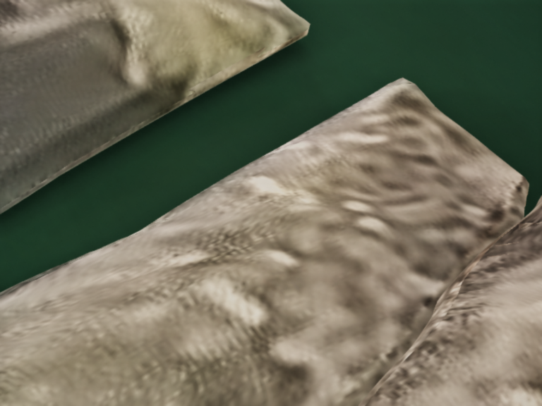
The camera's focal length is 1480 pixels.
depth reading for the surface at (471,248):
15 inches
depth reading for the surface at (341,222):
15 inches
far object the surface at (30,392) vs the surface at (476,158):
the surface at (476,158)
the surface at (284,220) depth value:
15 inches
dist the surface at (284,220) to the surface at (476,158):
3 inches
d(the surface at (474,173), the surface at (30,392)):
6 inches
